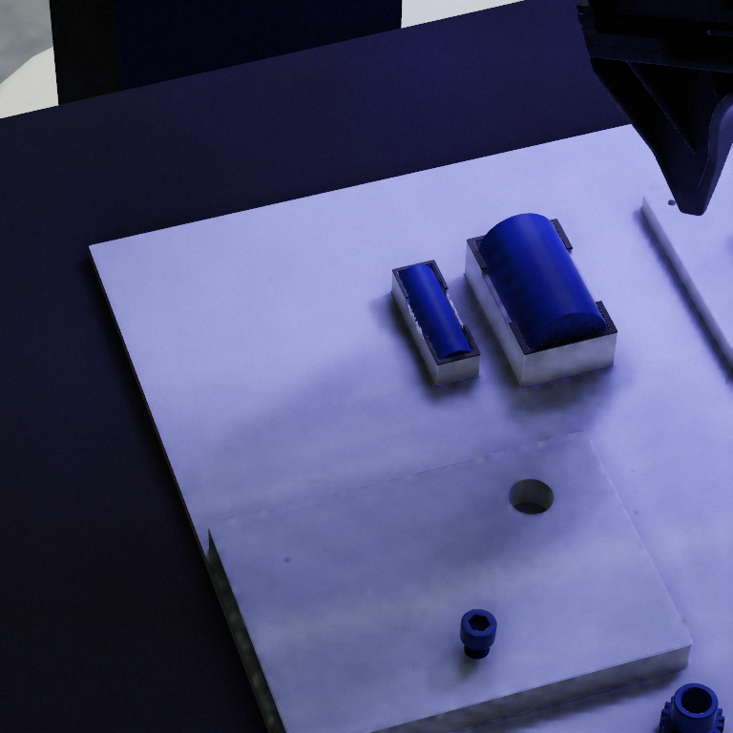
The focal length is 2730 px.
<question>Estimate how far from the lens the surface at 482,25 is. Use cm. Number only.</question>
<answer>122.6</answer>
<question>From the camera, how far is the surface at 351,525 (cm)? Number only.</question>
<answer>100.8</answer>
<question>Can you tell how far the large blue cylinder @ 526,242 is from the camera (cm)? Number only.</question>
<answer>108.0</answer>
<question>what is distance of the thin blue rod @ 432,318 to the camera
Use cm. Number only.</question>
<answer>107.7</answer>
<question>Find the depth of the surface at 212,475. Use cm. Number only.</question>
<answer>104.1</answer>
